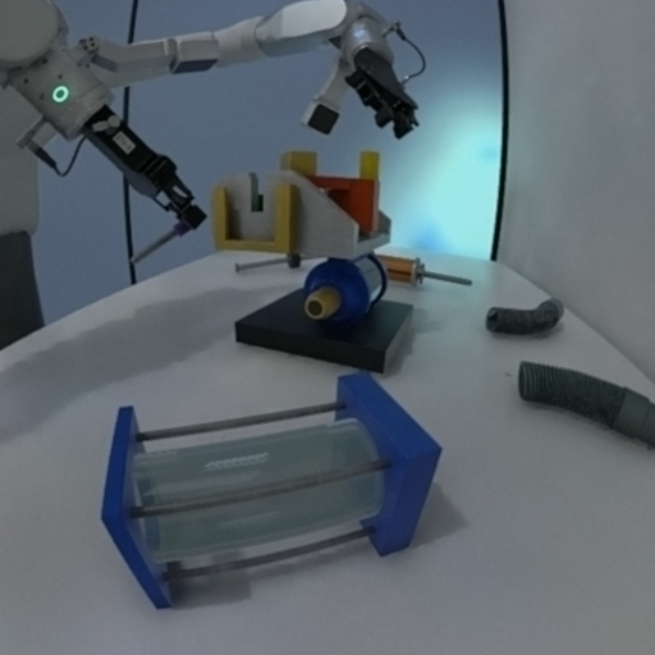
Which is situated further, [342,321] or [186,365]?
[342,321]

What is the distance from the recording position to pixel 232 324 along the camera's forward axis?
0.979ft

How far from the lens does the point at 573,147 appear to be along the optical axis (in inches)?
16.86

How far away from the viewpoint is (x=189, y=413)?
17.3 cm

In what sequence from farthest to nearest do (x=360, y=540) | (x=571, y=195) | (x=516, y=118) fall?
(x=516, y=118) → (x=571, y=195) → (x=360, y=540)

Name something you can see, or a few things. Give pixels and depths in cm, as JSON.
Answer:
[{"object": "dark grey ribbed pipe", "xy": [495, 320], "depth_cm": 31.8}, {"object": "orange cylinder", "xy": [401, 274], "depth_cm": 44.1}, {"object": "mechanical component", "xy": [360, 323], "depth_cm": 25.9}]

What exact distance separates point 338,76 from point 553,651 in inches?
22.20

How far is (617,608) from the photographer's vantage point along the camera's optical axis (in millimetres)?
67

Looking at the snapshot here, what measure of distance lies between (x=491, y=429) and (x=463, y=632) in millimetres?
116

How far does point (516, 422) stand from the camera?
178 millimetres

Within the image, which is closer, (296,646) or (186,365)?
(296,646)

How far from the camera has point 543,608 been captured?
76 mm

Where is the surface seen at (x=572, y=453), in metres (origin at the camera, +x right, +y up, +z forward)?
(0.132, -0.062, 0.151)

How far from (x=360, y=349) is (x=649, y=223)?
0.353 metres

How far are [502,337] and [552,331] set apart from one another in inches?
3.35

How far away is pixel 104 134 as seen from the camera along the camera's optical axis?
227 millimetres

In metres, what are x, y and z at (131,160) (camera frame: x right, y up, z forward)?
(-0.162, 0.146, 0.250)

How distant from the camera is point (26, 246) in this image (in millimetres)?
413
